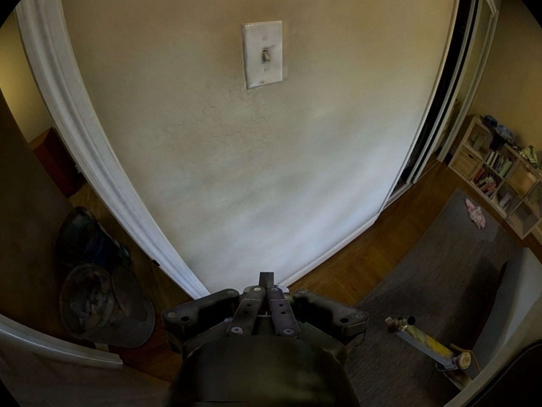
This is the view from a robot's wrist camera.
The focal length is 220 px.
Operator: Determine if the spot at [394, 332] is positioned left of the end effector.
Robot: No
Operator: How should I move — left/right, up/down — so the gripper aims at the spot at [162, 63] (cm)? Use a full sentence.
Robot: The lateral and vertical move bringing the gripper in line with the spot at [162, 63] is 15.5 cm left and 27.3 cm up.
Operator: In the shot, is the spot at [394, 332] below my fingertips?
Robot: Yes.
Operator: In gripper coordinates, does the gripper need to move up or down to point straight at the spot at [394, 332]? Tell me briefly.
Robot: It's down in the gripper's frame.
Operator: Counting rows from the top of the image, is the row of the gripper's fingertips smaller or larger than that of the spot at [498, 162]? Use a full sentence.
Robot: The row number is larger for the gripper's fingertips.
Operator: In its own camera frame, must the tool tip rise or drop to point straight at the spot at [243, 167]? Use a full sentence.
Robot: In this camera frame, the fingers aim at the spot at [243, 167] once they move up.
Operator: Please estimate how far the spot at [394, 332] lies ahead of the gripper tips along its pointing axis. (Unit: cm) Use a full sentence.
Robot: Counting only the direction the gripper points, the spot at [394, 332] is ahead of the jaw tips by 6.9 cm.
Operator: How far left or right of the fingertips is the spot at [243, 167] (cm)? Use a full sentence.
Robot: Taken left-right from the claw, the spot at [243, 167] is located 5.9 cm left.
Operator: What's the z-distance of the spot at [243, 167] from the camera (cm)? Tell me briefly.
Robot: The scene depth at the spot at [243, 167] is 49.9 cm.
